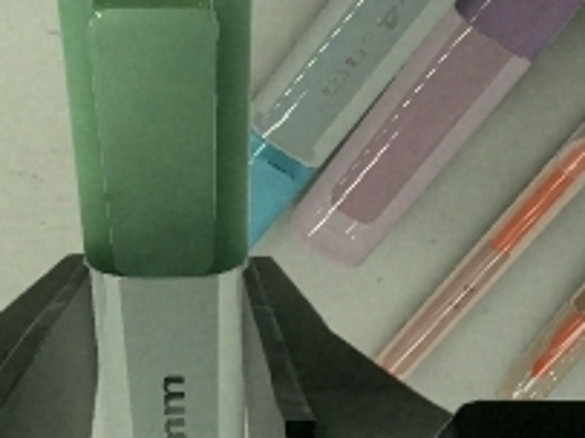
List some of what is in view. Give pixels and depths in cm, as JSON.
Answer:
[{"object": "purple capped highlighter", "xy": [419, 151], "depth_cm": 24.3}, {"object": "light blue capped highlighter", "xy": [327, 102], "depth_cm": 23.6}, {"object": "green capped highlighter", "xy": [191, 393], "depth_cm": 14.6}]

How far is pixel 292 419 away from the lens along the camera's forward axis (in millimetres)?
83

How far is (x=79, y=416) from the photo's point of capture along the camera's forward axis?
0.420 ft

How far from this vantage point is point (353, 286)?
0.934 ft

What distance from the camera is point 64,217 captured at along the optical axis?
0.886 ft

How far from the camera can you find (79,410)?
128mm

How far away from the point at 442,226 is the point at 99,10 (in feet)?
0.598

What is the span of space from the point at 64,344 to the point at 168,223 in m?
0.020

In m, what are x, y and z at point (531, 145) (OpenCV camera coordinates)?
(0.063, -0.019, 0.262)

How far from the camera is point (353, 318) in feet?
0.954

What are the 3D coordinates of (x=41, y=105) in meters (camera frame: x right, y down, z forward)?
(-0.067, -0.030, 0.252)

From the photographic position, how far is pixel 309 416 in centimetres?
8.4

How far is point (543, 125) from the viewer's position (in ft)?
0.850
